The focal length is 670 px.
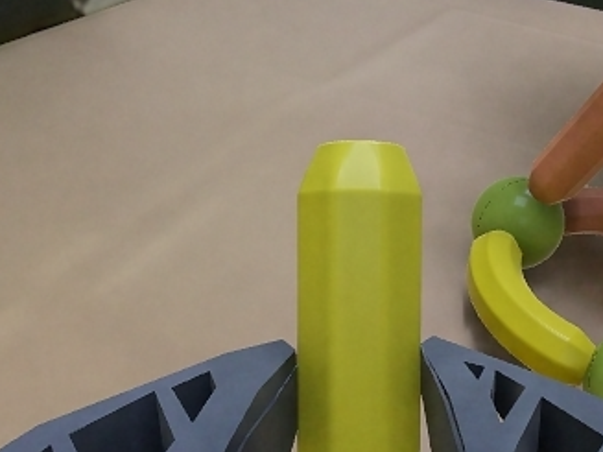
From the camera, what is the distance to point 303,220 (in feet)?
0.305

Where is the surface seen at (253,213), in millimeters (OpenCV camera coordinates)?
(-18, -5, 271)

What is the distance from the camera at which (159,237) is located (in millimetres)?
255

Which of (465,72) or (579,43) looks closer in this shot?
(465,72)

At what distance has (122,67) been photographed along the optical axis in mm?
384

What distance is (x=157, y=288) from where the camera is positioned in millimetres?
230

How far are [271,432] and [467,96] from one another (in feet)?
1.093

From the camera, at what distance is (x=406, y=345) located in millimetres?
89

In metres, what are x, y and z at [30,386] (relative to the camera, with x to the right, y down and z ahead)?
(-0.073, 0.044, 0.193)

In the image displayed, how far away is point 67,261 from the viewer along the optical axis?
0.241 metres

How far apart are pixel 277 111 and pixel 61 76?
11.2 cm

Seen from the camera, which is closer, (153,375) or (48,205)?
(153,375)

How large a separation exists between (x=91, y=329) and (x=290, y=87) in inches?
8.03

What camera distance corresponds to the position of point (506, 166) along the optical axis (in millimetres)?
314

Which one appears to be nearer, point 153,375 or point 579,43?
point 153,375

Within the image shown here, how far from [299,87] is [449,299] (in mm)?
186

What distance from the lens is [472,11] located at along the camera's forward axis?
1.718 ft

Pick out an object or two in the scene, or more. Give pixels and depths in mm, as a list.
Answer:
- yellow curved stick (528, 333): 184 mm
- green ball (543, 238): 225 mm
